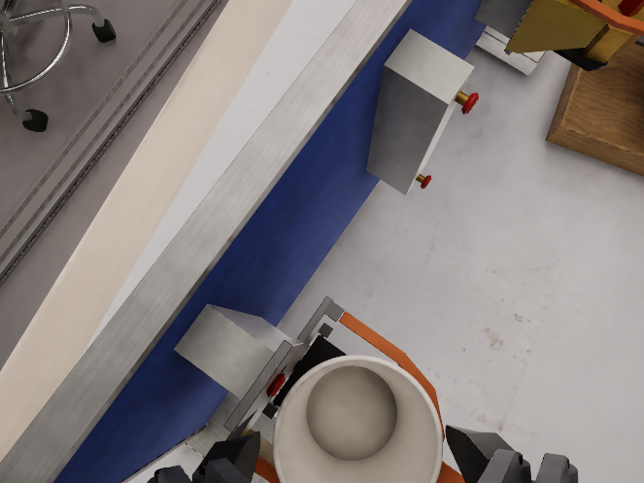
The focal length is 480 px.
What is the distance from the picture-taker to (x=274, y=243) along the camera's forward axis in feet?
0.759

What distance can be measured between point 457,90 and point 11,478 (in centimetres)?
21.7

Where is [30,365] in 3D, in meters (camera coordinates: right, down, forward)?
(-0.279, 0.119, 0.464)

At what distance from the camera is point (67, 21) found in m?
1.046

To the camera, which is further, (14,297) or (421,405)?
(14,297)

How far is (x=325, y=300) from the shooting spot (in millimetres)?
230

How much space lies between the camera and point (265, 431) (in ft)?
1.314

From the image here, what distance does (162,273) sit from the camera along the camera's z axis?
0.163m

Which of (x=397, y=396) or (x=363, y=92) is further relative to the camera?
(x=397, y=396)

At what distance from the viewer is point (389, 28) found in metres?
0.183

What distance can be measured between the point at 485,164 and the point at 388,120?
0.247 metres

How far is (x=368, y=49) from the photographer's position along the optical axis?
0.177 m

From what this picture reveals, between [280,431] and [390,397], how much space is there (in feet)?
0.303

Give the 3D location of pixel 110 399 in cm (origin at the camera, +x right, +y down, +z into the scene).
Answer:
(-6.9, 5.2, 15.7)

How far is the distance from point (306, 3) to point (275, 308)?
342mm

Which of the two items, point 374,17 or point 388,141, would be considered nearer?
point 374,17

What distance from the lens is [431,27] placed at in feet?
0.825
